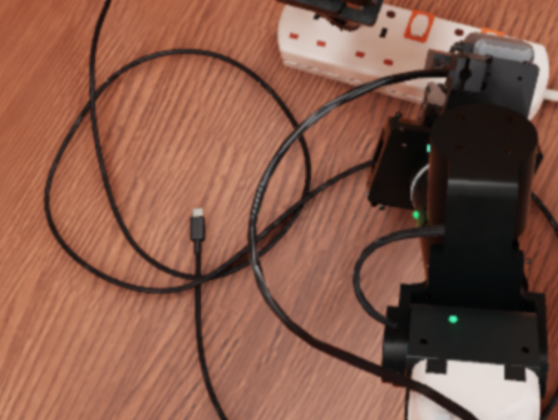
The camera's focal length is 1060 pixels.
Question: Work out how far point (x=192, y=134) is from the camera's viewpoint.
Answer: 81.9 cm

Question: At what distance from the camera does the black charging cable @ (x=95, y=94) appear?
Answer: 83.5 cm

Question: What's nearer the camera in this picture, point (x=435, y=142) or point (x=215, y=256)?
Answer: Point (x=435, y=142)

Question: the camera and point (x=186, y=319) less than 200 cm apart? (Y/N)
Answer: Y

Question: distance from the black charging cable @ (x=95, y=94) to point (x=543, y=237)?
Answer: 36.0 cm

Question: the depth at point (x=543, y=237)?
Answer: 76.0 cm

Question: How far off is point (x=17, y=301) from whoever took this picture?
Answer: 79.4 cm

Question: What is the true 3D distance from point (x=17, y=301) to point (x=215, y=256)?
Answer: 15.4 cm

